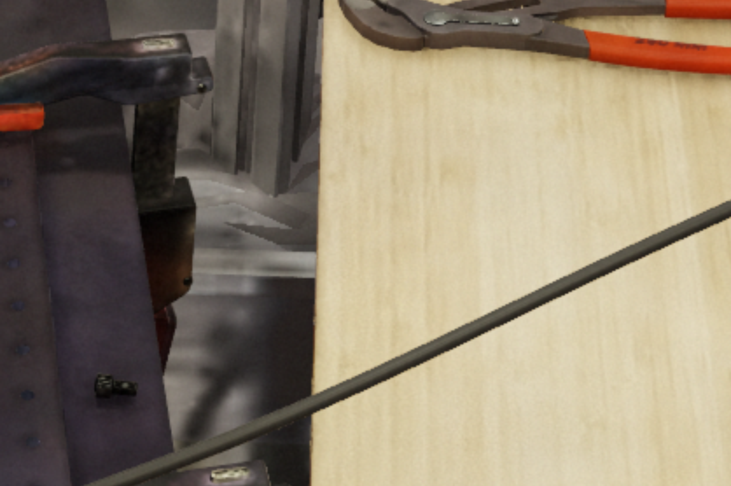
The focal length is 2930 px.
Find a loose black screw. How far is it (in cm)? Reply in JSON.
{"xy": [105, 388], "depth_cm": 112.1}
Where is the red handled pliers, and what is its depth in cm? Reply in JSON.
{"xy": [525, 27], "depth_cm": 128.7}
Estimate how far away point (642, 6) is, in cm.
131.1
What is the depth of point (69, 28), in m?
1.319
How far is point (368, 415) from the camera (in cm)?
110.4
